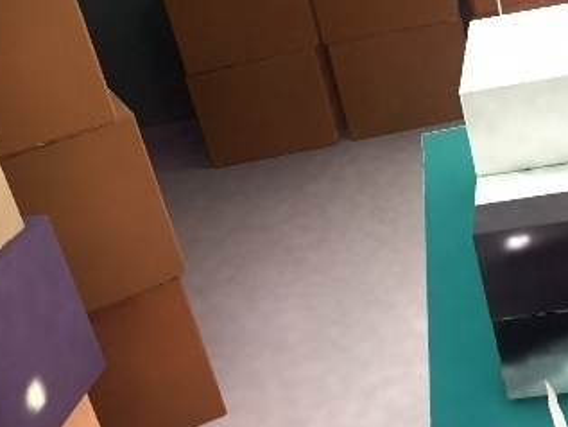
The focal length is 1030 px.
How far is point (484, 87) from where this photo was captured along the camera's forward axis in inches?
44.29

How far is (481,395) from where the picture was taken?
115.9 centimetres

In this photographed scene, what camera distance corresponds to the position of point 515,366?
1.11 metres

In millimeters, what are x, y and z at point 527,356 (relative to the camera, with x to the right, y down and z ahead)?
(266, 155, 1104)

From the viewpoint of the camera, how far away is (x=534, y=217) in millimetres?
1045

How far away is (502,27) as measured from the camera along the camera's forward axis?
1.31m

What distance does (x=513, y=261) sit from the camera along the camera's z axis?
41.55 inches

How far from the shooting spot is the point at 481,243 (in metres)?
1.05

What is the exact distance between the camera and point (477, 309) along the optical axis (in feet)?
4.34

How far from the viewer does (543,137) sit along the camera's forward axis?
1135mm

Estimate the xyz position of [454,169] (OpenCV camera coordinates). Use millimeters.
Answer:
(294, -75, 1741)
